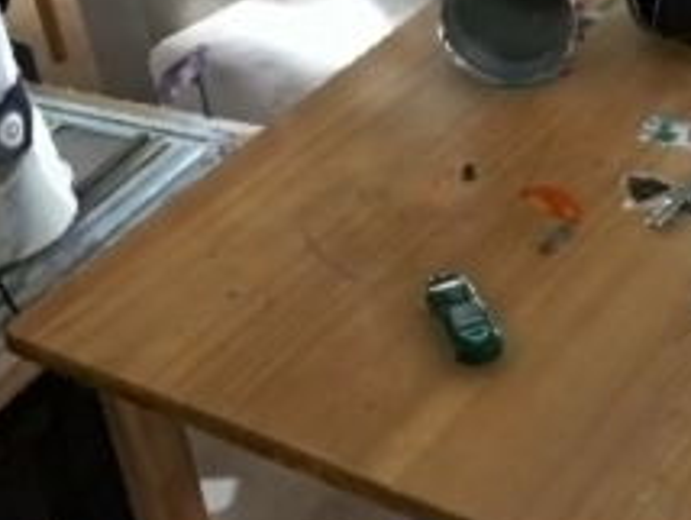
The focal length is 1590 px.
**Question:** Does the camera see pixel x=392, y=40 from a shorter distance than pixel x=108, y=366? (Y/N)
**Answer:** N

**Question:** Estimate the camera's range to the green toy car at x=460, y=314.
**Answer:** 86.4 cm

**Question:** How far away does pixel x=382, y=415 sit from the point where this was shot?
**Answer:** 83.3 cm

